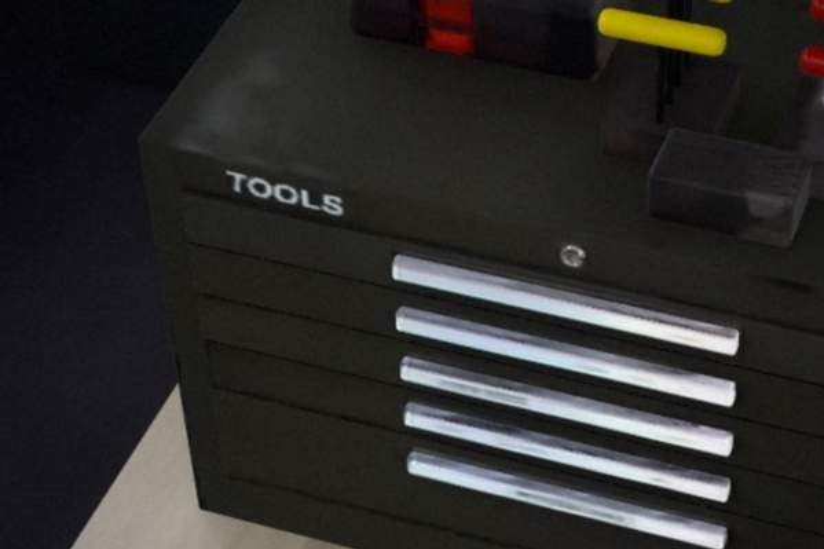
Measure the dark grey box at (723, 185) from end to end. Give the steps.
True size ~ 11.5 cm
Endpoints: (650, 171), (807, 203)
Size in the image = sqrt((807 - 650)**2 + (203 - 171)**2) = 160 px
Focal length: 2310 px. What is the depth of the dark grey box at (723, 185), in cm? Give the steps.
Depth = focal length * true size / size in the image = 2310 * 11.5 / 160 = 166.0 cm
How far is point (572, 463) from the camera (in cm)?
179.0
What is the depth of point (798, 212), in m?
1.63
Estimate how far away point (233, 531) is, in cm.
199.2
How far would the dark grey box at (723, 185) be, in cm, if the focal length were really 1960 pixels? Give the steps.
Depth = focal length * true size / size in the image = 1960 * 11.5 / 160 = 140.9 cm
